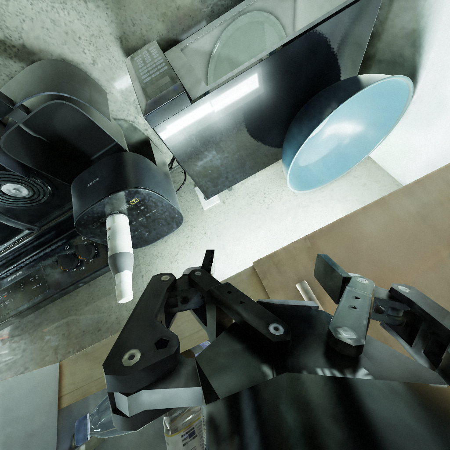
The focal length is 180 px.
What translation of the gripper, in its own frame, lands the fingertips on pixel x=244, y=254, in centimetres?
1.7 centimetres to the right, 17.3 centimetres down, 37.5 centimetres forward
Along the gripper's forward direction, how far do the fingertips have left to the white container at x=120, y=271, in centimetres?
19.7 centimetres
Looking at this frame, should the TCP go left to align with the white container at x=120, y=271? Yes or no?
yes
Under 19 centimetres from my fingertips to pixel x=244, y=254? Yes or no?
no
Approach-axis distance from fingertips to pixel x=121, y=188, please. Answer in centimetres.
28.0 centimetres
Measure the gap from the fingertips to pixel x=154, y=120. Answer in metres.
0.330 metres
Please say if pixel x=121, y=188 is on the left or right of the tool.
left
